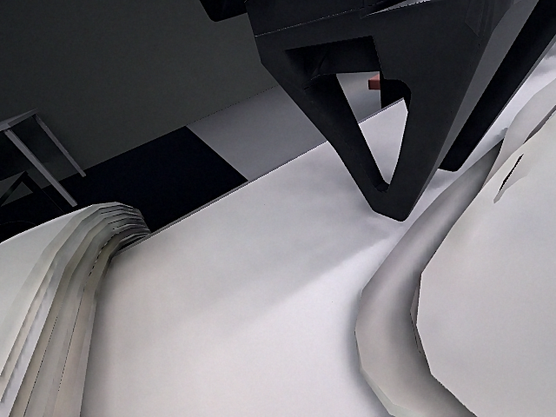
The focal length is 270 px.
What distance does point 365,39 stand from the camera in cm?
6.5

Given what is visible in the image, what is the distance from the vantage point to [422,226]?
0.101 metres

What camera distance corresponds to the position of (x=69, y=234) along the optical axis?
5.11 inches

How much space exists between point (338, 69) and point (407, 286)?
0.070 metres

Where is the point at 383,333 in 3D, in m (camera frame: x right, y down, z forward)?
(0.030, 0.036, 0.076)

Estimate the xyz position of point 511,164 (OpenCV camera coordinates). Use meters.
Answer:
(0.080, -0.015, 0.091)

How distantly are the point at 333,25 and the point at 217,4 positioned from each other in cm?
9.6

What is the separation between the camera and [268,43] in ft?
0.260

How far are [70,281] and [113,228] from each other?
0.050m

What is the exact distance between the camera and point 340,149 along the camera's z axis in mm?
101

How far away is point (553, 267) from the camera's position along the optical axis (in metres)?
0.065

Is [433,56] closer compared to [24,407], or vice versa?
[433,56]

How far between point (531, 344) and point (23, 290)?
5.85 inches

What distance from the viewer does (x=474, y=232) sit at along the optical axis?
7.9 cm

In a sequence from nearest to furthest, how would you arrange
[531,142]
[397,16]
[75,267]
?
[397,16] < [531,142] < [75,267]

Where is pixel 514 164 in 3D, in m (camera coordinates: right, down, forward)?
(0.081, -0.015, 0.091)

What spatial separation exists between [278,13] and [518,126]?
109 millimetres

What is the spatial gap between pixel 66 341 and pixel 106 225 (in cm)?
7.6

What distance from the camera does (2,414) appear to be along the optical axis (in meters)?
0.070

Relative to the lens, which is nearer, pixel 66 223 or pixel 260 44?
pixel 260 44

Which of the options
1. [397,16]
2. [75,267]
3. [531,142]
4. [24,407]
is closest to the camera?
[397,16]

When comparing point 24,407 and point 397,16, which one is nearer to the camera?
point 397,16

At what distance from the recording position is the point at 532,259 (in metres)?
0.068
